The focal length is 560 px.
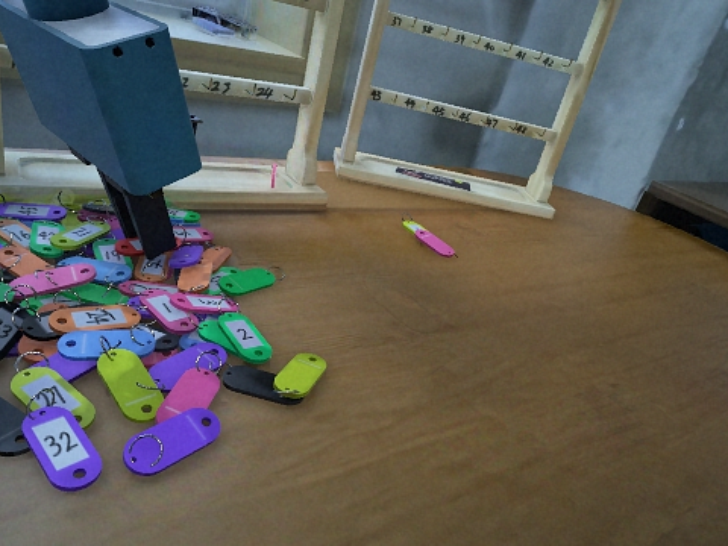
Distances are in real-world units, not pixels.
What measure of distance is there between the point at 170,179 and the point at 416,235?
11.79 inches

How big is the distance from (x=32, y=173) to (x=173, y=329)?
0.24 meters

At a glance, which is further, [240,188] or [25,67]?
[240,188]

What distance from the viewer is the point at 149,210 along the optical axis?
38.7 centimetres

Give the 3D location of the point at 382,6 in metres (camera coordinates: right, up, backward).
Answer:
(0.022, 0.305, -0.639)

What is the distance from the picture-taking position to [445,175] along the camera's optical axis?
0.79 m

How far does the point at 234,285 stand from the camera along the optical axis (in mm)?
409

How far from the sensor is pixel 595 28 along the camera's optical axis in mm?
683

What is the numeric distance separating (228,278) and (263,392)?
0.12 metres

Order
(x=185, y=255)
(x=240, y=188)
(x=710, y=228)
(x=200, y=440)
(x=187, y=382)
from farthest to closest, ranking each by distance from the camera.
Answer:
(x=710, y=228), (x=240, y=188), (x=185, y=255), (x=187, y=382), (x=200, y=440)

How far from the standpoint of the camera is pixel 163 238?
1.338ft

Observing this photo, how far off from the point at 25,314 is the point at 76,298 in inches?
1.25

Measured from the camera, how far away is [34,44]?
0.32m

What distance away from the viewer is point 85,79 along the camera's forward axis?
283 millimetres

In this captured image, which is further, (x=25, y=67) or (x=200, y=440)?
(x=25, y=67)

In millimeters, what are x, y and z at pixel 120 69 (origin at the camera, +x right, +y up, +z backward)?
(-121, 101, -279)

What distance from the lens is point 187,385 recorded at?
305 mm
